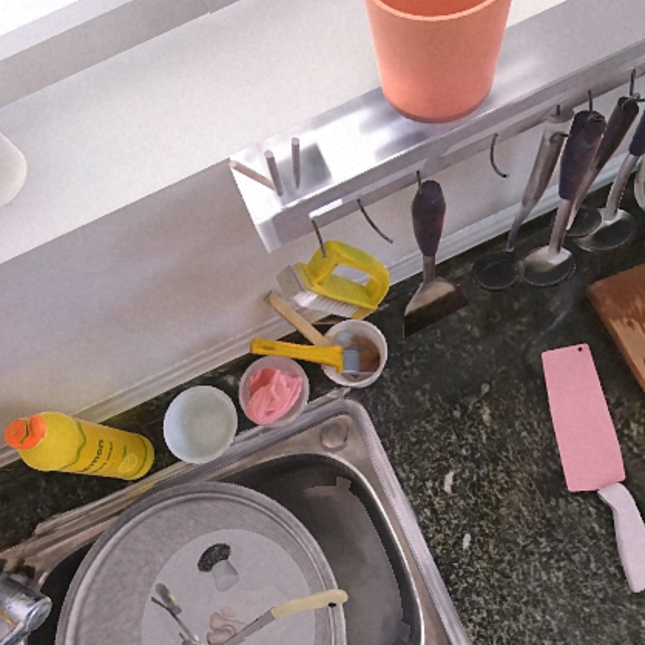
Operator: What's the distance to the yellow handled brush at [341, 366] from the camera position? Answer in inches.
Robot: Looks like 29.5 inches.
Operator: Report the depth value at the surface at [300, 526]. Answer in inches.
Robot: About 28.9 inches from the camera.
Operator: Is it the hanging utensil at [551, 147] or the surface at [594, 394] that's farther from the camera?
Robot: The more distant is the surface at [594, 394].
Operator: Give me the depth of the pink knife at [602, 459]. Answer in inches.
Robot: Its depth is about 28.2 inches.
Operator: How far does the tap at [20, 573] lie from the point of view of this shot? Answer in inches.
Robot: Somewhere near 30.3 inches.
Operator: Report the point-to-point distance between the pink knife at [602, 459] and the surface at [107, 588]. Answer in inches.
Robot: I'd say 25.2 inches.
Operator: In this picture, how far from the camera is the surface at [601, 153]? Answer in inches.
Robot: Approximately 21.5 inches.
